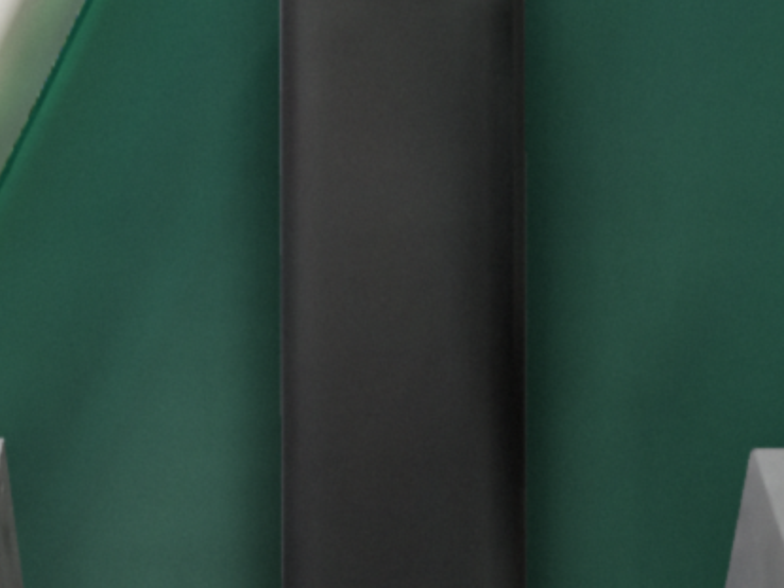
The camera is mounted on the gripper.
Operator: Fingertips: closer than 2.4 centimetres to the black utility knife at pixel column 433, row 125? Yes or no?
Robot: no
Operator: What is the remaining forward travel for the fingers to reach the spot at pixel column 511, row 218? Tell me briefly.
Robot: That'd be 4 centimetres.
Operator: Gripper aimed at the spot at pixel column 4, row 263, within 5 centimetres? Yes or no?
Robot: yes
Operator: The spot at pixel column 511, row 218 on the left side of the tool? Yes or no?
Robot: no
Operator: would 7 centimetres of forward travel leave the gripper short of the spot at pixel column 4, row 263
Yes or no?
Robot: no
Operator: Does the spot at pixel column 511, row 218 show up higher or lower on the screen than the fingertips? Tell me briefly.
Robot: The spot at pixel column 511, row 218 is higher in the picture.
